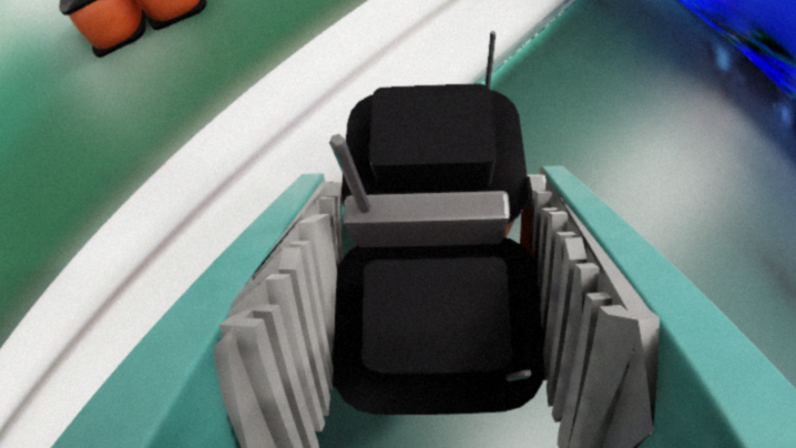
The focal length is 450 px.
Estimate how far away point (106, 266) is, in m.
0.110
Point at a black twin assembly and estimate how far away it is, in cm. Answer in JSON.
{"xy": [451, 284], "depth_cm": 5.5}
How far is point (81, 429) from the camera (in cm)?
2.1
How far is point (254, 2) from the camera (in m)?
0.154
